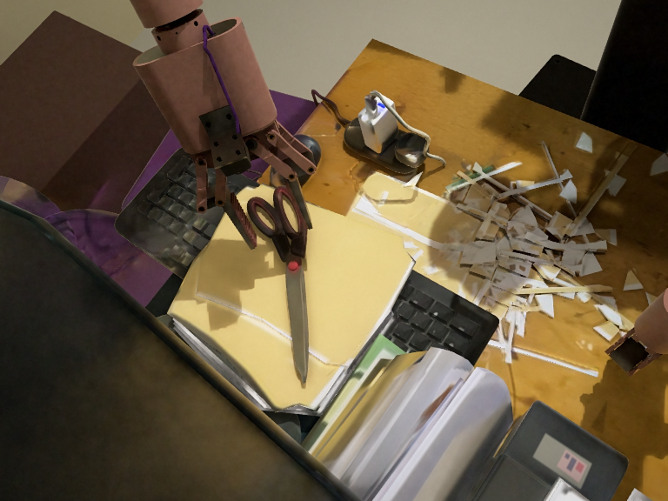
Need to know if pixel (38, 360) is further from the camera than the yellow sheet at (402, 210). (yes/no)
no

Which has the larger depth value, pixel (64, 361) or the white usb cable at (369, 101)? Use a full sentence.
Seen from the camera, of pixel (64, 361) and the white usb cable at (369, 101) the further one is the white usb cable at (369, 101).

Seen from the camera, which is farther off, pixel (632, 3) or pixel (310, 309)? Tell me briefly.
For pixel (632, 3) versus pixel (310, 309), the deeper object is pixel (632, 3).

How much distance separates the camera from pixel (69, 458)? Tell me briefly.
The scene depth at pixel (69, 458) is 200 millimeters.

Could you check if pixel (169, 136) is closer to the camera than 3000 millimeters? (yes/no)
yes

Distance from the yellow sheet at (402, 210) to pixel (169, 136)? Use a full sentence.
The 3D distance between pixel (169, 136) and the yellow sheet at (402, 210) comes to 759 millimeters.

